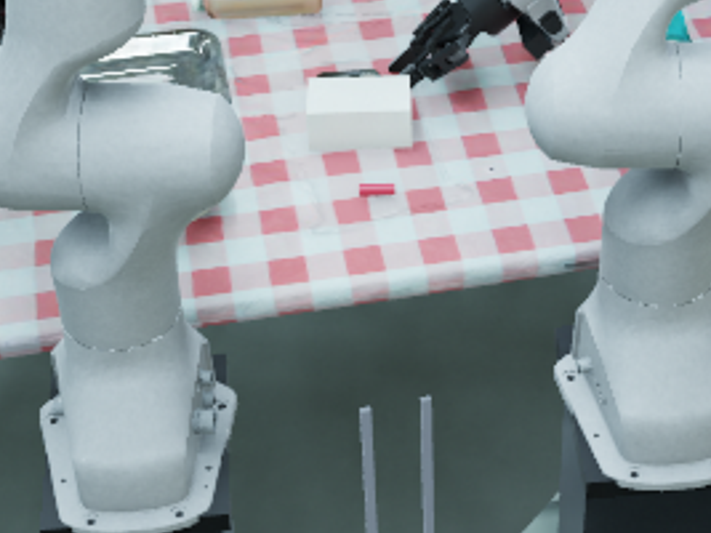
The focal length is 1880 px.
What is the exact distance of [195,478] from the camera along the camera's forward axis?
1.762 metres

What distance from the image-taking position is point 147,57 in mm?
2270

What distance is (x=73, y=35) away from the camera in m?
1.492

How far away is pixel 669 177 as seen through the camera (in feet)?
5.479

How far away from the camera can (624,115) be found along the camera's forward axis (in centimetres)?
156.8

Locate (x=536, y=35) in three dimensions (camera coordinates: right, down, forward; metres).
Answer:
(0.205, -0.261, 2.115)

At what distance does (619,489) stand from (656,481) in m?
0.037

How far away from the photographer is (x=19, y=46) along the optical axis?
151.5 cm

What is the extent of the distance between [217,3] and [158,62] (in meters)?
0.109

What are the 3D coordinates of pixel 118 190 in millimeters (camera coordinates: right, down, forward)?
(-196, -63, 1566)

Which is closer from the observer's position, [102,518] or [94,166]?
[94,166]

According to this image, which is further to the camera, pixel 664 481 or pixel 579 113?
pixel 664 481

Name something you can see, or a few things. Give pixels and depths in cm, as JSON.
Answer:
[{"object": "white box", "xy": [336, 123], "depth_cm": 210.7}]

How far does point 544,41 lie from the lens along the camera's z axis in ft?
6.951

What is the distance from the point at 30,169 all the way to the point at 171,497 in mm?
351

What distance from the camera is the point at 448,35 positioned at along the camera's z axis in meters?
2.127

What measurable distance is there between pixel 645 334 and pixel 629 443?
0.102m
